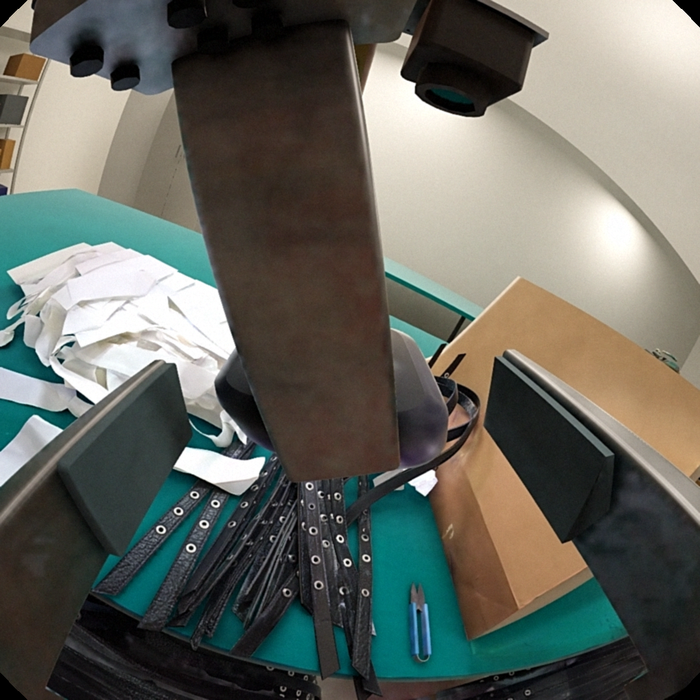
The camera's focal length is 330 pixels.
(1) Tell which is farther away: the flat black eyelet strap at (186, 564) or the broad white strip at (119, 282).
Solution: The broad white strip.
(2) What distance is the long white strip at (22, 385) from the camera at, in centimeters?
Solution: Approximately 26.6 cm.
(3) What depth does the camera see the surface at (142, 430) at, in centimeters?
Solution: Approximately 5.6 cm.
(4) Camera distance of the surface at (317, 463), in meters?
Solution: Approximately 0.059 m.
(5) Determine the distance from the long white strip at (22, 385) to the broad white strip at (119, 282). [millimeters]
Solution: Approximately 201 mm.
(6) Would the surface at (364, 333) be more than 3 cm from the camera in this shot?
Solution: Yes.
